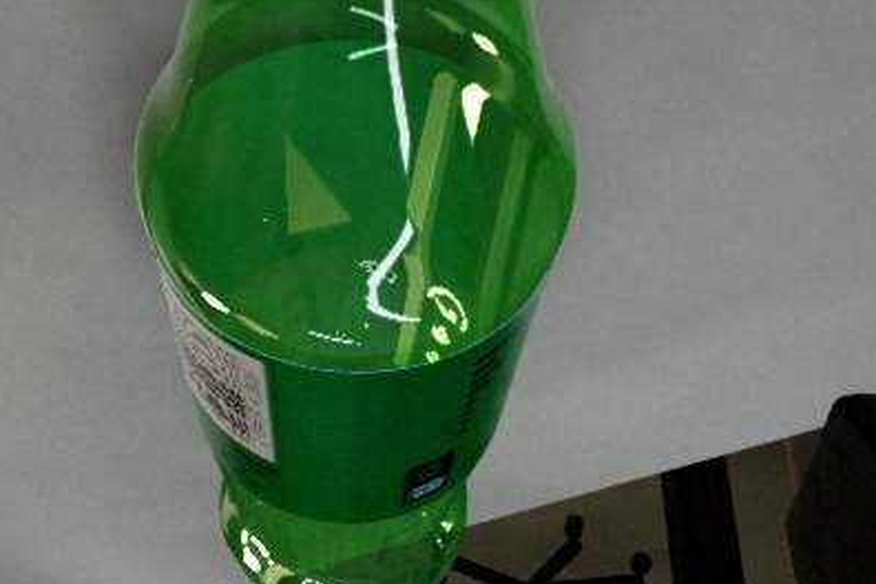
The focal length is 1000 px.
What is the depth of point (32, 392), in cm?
29.3
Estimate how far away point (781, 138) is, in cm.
18.3
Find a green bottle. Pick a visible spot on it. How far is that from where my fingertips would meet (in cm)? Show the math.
Where the fingertips would meet: at (332, 456), depth ≈ 10.4 cm
Green bottle: at (370, 56), depth ≈ 10.3 cm
Ahead = object depth - fingertip depth = 10.3 - 10.4 = -0.1 cm
Right of the fingertips ≈ 0.4 cm
Down from the fingertips ≈ -4.1 cm
Distance = √(ahead² + right² + down²) = √((-0.1)² + 0.4² + (-4.1)²) = 4.1 cm
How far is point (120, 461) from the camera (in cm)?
33.7
